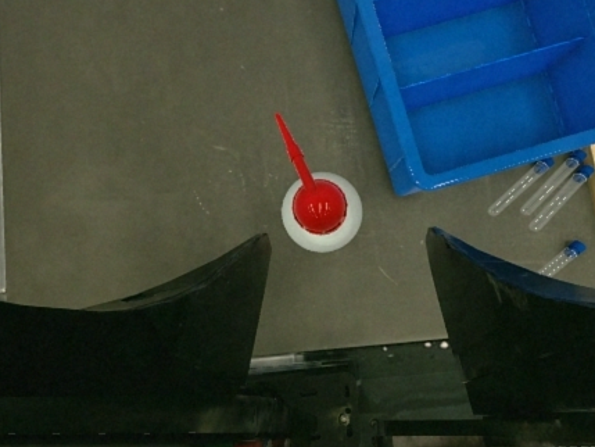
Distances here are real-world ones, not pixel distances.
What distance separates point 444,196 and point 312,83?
0.611 feet

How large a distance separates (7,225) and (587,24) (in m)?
0.587

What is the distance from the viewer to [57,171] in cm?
34.1

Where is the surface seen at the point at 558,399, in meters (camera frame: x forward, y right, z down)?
(0.054, 0.057, 0.038)

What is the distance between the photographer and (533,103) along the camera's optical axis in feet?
0.874

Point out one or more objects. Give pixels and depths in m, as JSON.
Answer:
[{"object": "blue compartment box", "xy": [508, 65], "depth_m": 0.232}]

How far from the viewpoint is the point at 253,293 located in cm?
13.2

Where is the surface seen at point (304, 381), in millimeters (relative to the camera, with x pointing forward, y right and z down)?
(269, 11, 147)

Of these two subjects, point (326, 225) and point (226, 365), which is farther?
point (326, 225)

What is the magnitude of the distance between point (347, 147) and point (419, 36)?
5.52 inches

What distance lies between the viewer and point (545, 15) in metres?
0.246

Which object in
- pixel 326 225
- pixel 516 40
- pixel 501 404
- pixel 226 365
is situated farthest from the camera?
pixel 516 40

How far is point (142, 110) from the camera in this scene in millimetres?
331

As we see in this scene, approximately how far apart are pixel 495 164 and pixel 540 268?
0.514 feet

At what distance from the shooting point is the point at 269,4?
317 mm

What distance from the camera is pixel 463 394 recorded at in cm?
27.0

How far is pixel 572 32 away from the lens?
0.224 meters

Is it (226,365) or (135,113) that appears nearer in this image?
(226,365)
